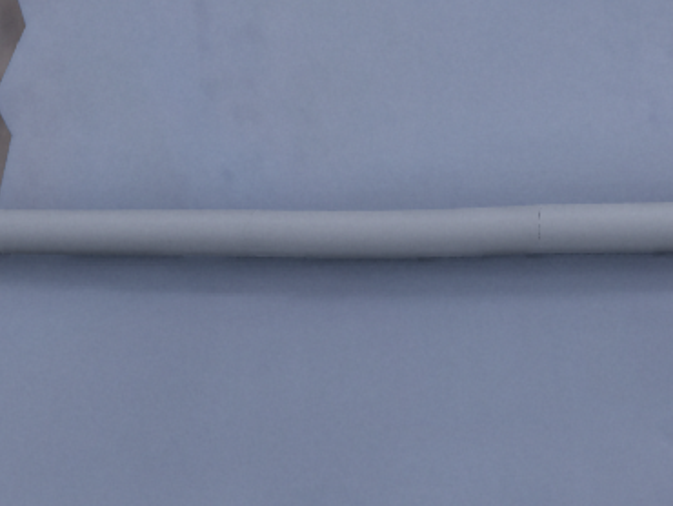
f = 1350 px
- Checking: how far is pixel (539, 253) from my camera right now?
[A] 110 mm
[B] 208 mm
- [B]
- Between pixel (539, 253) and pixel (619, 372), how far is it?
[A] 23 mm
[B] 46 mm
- [A]
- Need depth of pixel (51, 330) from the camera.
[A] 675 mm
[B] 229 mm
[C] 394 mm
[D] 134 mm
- [B]
